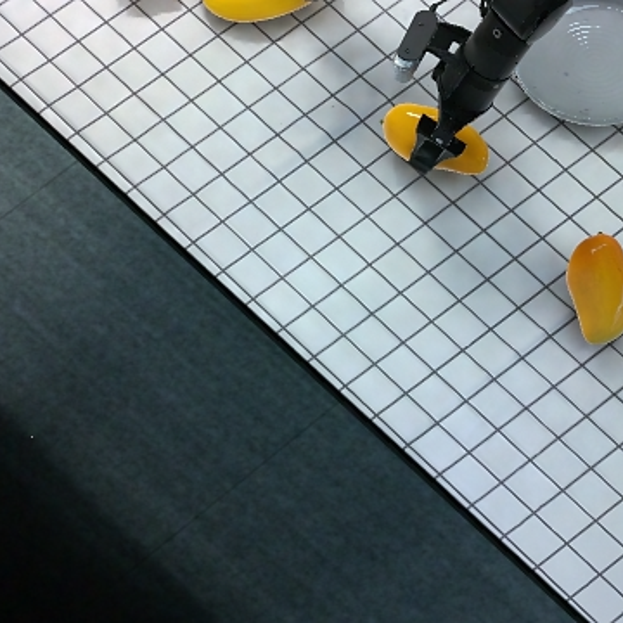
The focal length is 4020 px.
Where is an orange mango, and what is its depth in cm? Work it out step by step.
Pixel: (592, 279)
Edge pixels: (586, 238), (617, 337)
Size in the image = √((617 − 586)² + (337 − 238)²) = 104 px
Physical size ≈ 11.0 cm
Distance = focal length × physical size ÷ size in the image = 4020 × 11.0 ÷ 104 = 425.2 cm
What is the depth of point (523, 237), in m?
4.204
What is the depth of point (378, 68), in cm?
432.8
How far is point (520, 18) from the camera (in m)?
4.052
